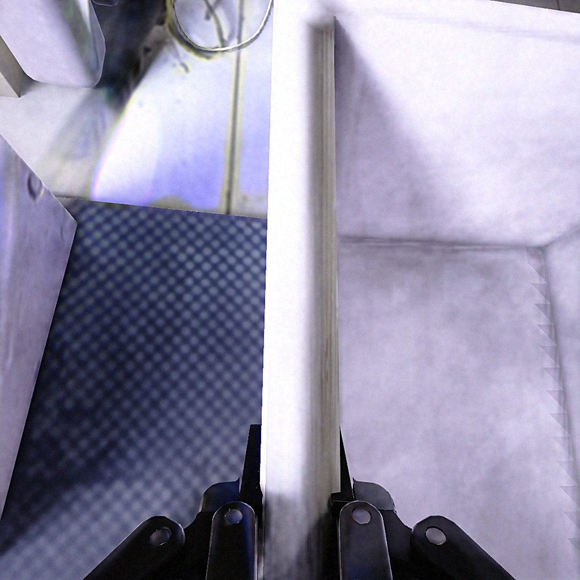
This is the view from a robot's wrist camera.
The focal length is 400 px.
Prompt: Estimate the real-world distance between the point at 523,524 and the white wire at 243,42. Use inches. Leave out the unit.
Response: 28.2

Prompt: Tell me if the white wire at 243,42 is beyond 10 in from the camera. Yes or no?
Response: yes

Prompt: From where this photo was taken, how far away is the point at 337,126, in inches? Leave out the unit.
Response: 8.7

Prompt: What's the depth to the point at 501,216, in inches? Leave out the unit.
Response: 12.6

